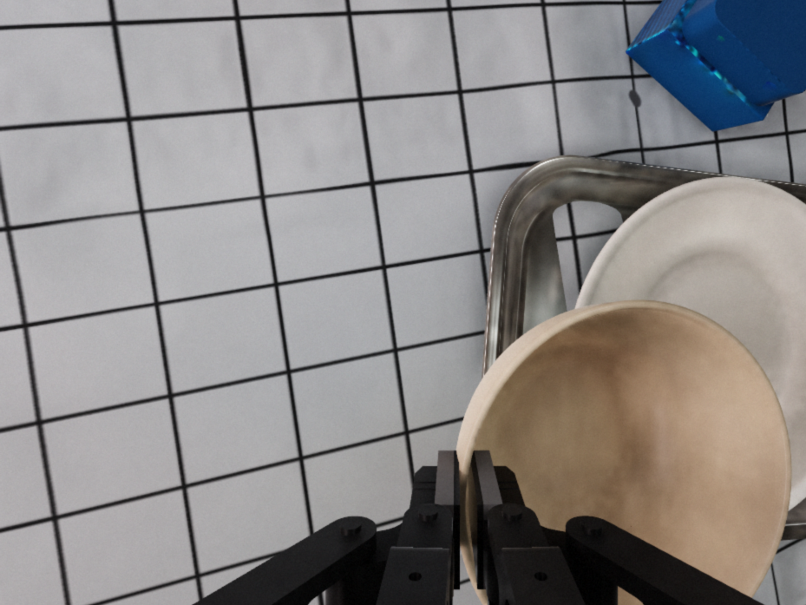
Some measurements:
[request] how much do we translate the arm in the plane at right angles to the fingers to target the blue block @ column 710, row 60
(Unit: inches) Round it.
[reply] right 5 inches, up 6 inches
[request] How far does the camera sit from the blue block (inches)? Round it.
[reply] 10 inches
